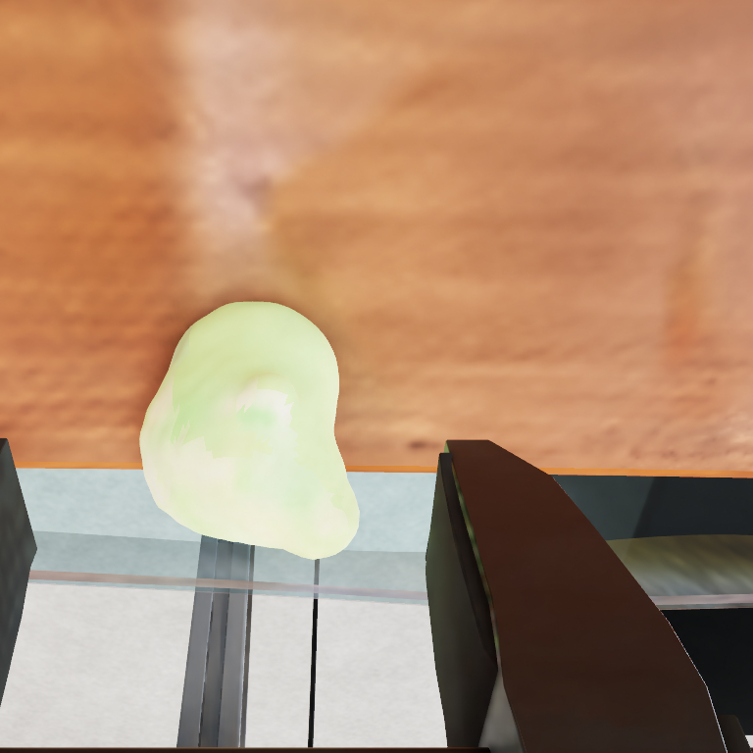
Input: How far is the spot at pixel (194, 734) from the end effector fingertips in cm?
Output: around 19.2 cm
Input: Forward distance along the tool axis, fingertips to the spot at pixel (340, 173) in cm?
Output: around 3.2 cm
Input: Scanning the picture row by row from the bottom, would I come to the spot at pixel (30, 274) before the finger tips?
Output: no
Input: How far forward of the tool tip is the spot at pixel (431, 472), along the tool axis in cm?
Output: around 3.2 cm
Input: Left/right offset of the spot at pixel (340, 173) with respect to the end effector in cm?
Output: right by 1.5 cm
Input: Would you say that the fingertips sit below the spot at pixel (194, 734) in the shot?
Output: no
